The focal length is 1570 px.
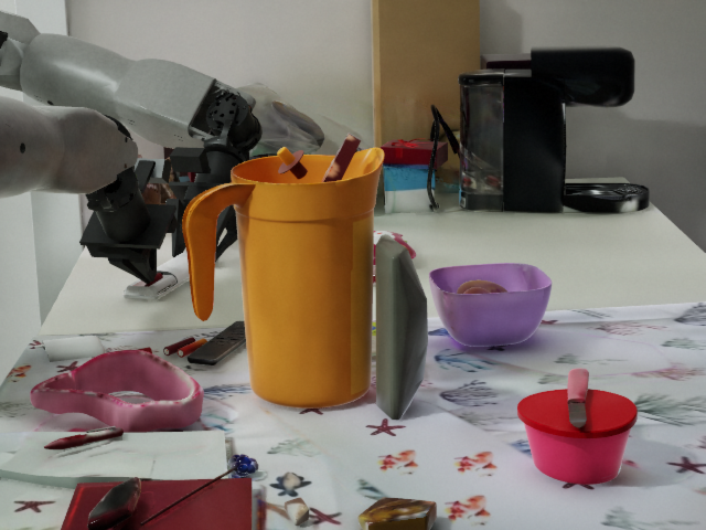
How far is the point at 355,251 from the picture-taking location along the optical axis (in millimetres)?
1482

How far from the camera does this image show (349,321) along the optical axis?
4.907ft

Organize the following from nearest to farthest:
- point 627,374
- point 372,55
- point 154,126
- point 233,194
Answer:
point 233,194 < point 627,374 < point 154,126 < point 372,55

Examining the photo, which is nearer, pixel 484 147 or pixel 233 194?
pixel 233 194

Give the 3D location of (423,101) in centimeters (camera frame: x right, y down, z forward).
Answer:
(11.0, -25.7, 245.3)

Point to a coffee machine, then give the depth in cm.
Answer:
(523, 192), 233.0 cm

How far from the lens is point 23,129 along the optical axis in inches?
59.23

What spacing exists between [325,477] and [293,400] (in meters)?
0.173

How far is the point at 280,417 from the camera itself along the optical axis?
4.907ft

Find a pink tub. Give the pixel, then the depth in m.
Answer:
[560, 452], 1.306 m

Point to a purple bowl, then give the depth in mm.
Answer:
(530, 296), 1657 mm

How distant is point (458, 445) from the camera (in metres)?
1.412

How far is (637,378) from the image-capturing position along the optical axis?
5.189 feet

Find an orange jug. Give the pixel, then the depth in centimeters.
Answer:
[297,313], 148.1 centimeters

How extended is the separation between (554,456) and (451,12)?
1238mm

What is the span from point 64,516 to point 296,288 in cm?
32.3

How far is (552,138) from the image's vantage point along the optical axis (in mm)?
2302

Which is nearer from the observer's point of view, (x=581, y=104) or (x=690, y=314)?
(x=690, y=314)

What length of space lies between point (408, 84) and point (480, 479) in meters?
1.206

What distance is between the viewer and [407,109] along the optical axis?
245.5 cm

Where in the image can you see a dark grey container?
[397,276]

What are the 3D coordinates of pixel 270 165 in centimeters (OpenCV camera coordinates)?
(-8.2, -10.0, 157.2)
